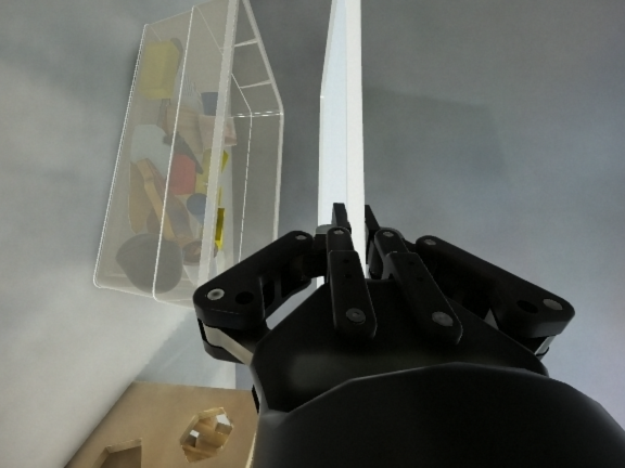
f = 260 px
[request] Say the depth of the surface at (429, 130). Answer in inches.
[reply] 18 inches
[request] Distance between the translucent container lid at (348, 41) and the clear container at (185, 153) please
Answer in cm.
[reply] 16 centimeters
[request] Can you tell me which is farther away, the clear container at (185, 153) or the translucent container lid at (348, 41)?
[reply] The clear container
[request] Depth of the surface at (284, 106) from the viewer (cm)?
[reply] 49 centimeters
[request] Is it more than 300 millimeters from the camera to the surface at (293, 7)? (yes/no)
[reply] Yes
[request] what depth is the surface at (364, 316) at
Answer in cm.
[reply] 7 centimeters
